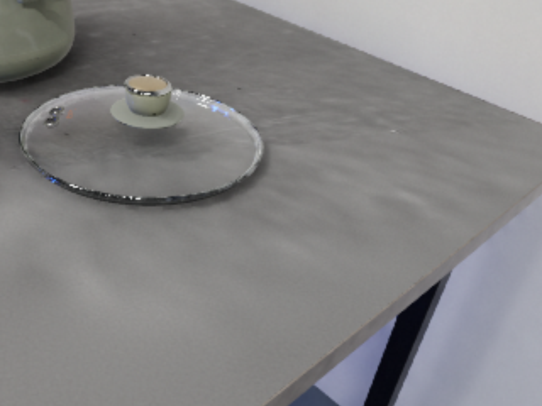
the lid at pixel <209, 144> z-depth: 54.0 centimeters
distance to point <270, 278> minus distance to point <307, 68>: -39.0 centimeters
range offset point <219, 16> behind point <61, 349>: 62.8 centimeters
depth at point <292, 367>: 36.5 centimeters
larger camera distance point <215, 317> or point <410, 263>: point <410, 263>
